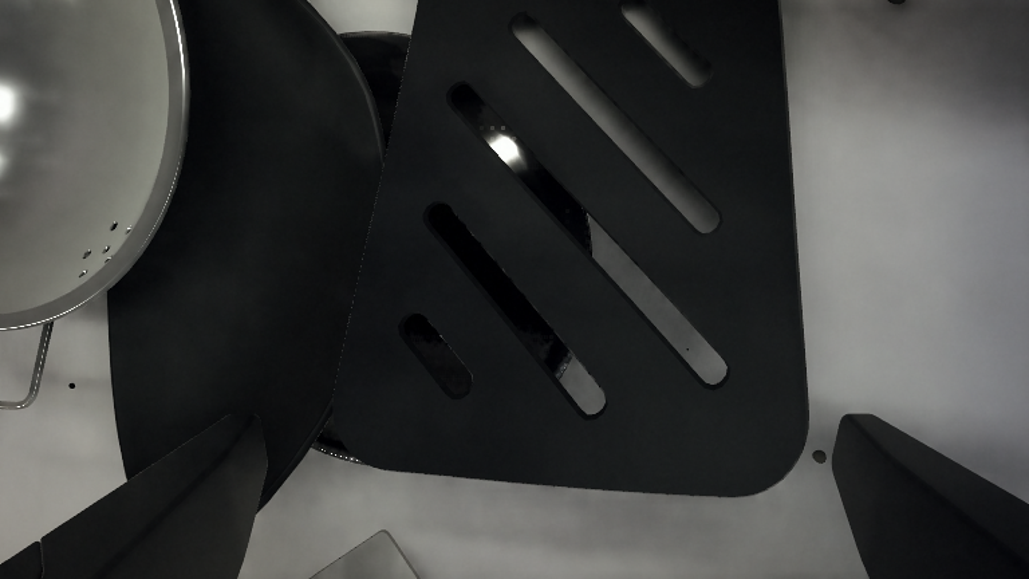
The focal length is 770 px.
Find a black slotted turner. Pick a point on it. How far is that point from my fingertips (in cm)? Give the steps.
Where the fingertips would meet: pixel (549, 443), depth ≈ 11.7 cm
Black slotted turner: pixel (741, 279), depth ≈ 12.2 cm
Ahead = object depth − fingertip depth = 12.2 − 11.7 = 0.5 cm
Right of the fingertips ≈ 3.1 cm
Down from the fingertips ≈ -2.5 cm
Total distance = √(ahead² + right² + down²) = √(0.5² + 3.1² + (-2.5)²) = 4.0 cm
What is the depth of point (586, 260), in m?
0.128
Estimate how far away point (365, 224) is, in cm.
15.2
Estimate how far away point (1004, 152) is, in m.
0.138
